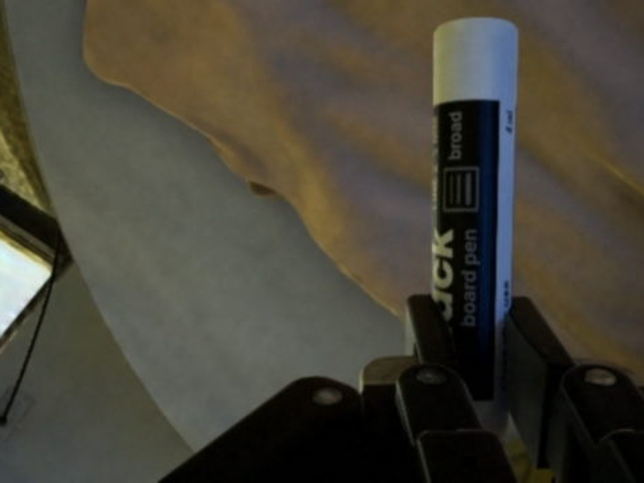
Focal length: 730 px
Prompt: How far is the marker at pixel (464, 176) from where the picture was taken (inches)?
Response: 6.1

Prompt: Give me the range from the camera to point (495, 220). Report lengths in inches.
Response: 6.1

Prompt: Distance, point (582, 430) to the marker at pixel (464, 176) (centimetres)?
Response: 6.1

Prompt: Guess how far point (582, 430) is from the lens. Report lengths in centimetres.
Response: 11.3

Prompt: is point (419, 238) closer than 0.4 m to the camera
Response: Yes.

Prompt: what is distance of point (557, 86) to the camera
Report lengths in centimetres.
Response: 21.5

